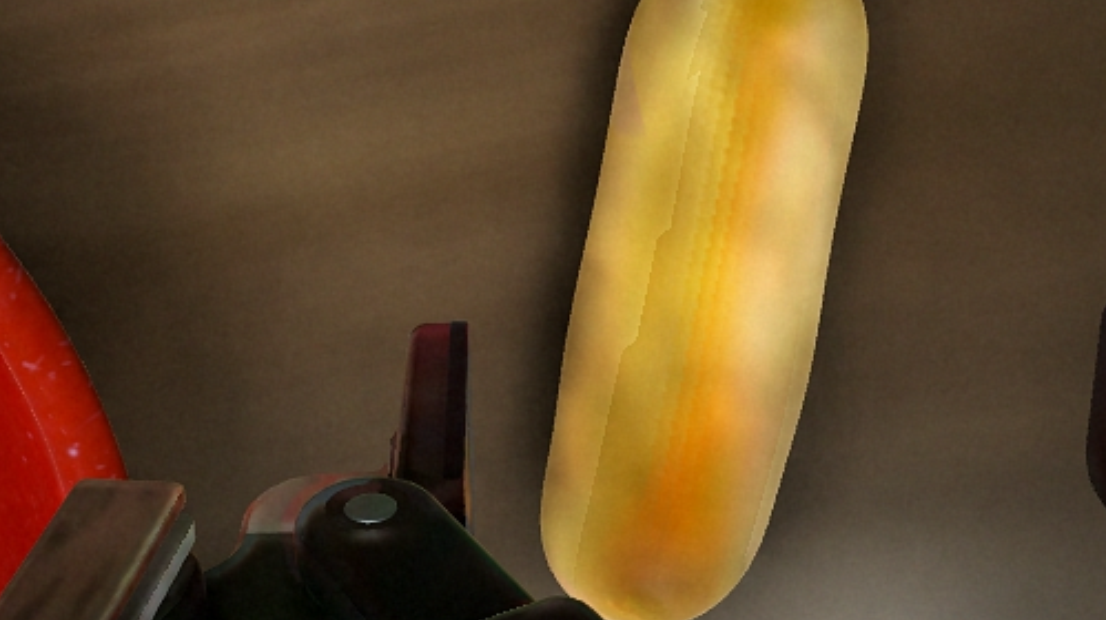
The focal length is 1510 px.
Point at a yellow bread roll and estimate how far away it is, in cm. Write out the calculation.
Location: (672, 455)
Edges: (585, 248), (822, 294)
Apparent span = sqrt((822 - 585)^2 + (294 - 248)^2) = 241 px
Real span: about 3.1 cm
Depth = focal length * real span / apparent span = 1510 * 3.1 / 241 = 19.4 cm
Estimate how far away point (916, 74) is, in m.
0.20
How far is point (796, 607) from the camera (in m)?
0.23
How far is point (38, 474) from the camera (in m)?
0.21
